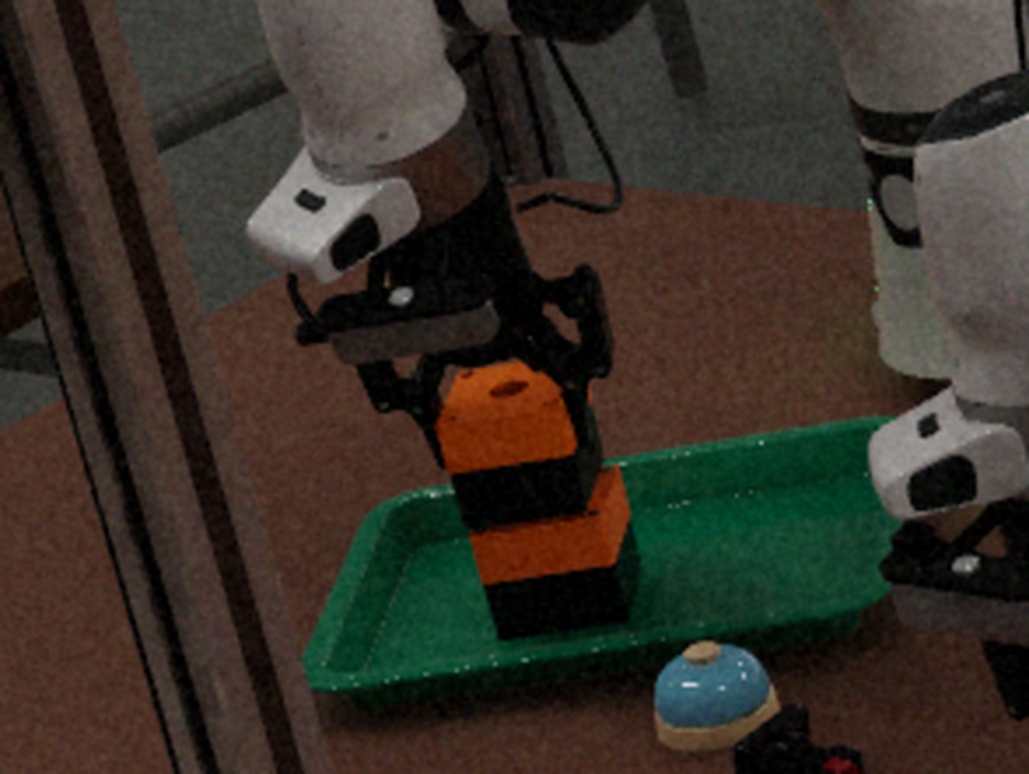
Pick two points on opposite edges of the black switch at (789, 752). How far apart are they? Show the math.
Actual span ~ 6.4 cm
Edges: (732, 752), (860, 752)
Apparent span = 860 - 732 = 128 px
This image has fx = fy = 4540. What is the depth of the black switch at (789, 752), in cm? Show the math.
Depth = focal length * actual span / apparent span = 4540 * 6.4 / 128 = 227.0 cm
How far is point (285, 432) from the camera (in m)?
2.931
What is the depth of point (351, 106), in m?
2.324
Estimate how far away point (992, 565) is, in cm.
200.2
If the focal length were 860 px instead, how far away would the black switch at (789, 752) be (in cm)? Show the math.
Depth = focal length * actual span / apparent span = 860 * 6.4 / 128 = 43.0 cm
